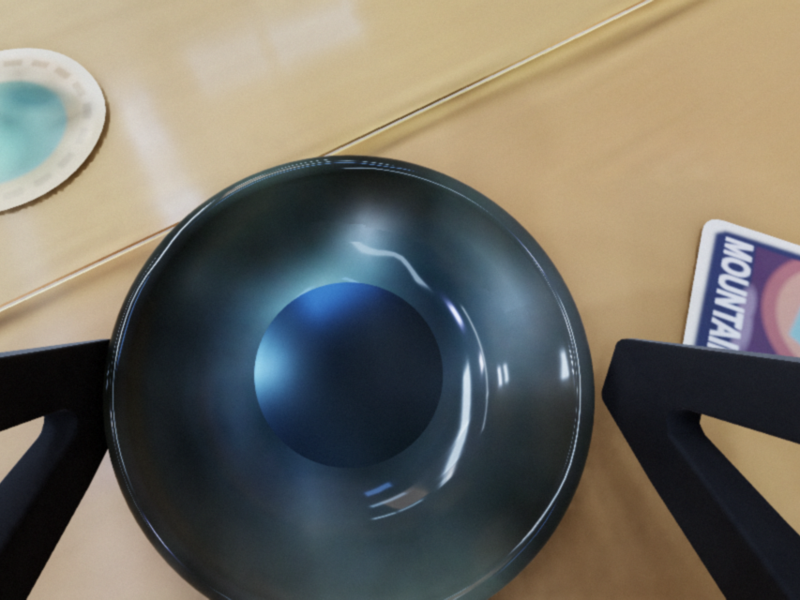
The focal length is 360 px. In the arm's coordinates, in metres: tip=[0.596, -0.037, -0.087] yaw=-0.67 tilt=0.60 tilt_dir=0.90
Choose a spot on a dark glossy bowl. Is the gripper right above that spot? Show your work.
Dark glossy bowl: at (308, 352)
Going straight down, the gripper lands at: (365, 369)
Error right in the picture: about -0.013 m
Error up in the picture: about 0.004 m
Picture right, in the arm's axes = (cos(yaw), sin(yaw)) = (cos(-0.67), sin(-0.67)) = (0.784, -0.621)
Picture up, in the arm's axes = (-sin(yaw), cos(yaw)) = (0.621, 0.784)
Move = error right * picture right + error up * picture up = -0.013 * (0.784, -0.621) + 0.004 * (0.621, 0.784) = (-0.008, 0.011) m
Goal = tip + move = (0.596, -0.037) + (-0.008, 0.011) = (0.588, -0.026) m
Length of the move = sqrt((-0.008)^2 + 0.011^2) = 0.014 m
Lined up (within 0.02 m)? 0.014 < 0.02, so yes
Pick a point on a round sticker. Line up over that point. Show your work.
Round sticker: at (15, 137)
Going straight down, the gripper lands at: (365, 369)
Error right in the picture: about -0.112 m
Error up in the picture: about 0.073 m
Picture right, in the arm's axes = (cos(yaw), sin(yaw)) = (cos(-0.67), sin(-0.67)) = (0.784, -0.621)
Picture up, in the arm's axes = (-sin(yaw), cos(yaw)) = (0.621, 0.784)
Move = error right * picture right + error up * picture up = -0.112 * (0.784, -0.621) + 0.073 * (0.621, 0.784) = (-0.042, 0.127) m
Goal = tip + move = (0.596, -0.037) + (-0.042, 0.127) = (0.554, 0.090) m
Length of the move = sqrt((-0.042)^2 + 0.127^2) = 0.134 m
Lined up already (within 0.02 m)? 0.134 >= 0.02, so no
